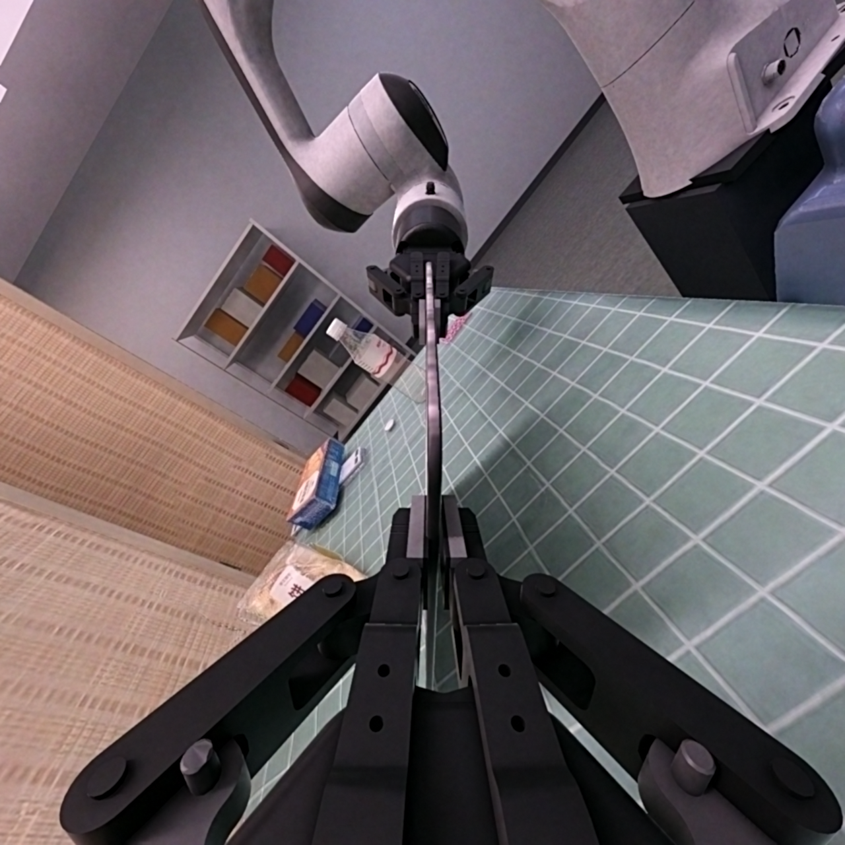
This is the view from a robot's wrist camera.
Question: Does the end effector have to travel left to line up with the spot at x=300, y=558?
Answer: yes

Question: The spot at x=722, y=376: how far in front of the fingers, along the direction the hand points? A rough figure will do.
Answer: 5 in

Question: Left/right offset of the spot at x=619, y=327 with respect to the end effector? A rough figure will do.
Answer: right: 8 in

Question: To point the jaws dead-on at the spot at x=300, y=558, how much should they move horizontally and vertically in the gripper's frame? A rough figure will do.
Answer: left: 7 in and down: 10 in

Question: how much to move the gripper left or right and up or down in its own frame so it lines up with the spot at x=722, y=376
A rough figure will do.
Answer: right: 9 in and up: 1 in

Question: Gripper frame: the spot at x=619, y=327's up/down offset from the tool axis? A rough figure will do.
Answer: up: 2 in

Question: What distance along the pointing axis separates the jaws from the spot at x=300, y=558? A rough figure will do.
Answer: 10 in

